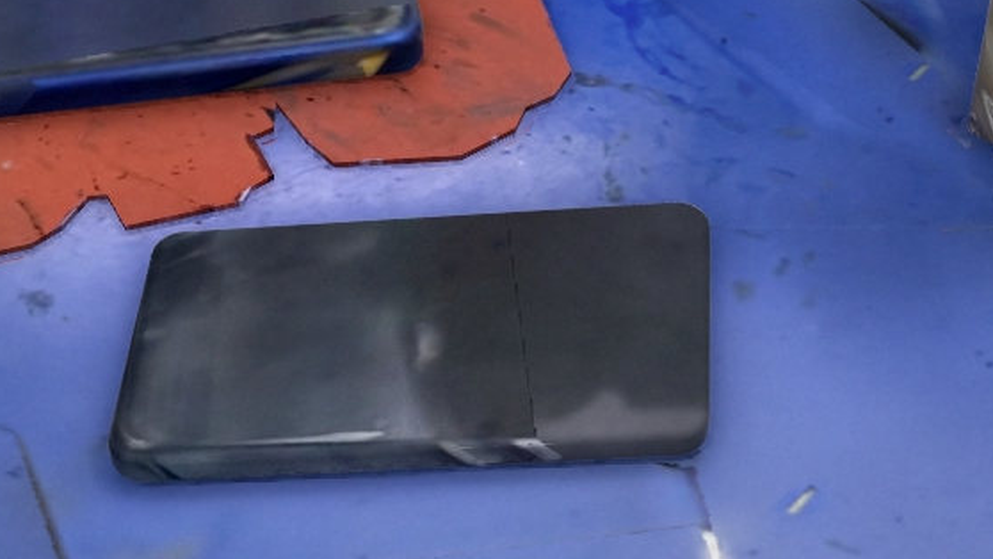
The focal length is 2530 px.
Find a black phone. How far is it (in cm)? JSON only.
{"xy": [529, 383], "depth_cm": 59.4}
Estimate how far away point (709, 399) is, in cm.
59.4
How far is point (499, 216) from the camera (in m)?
0.627
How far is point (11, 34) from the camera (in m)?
0.658
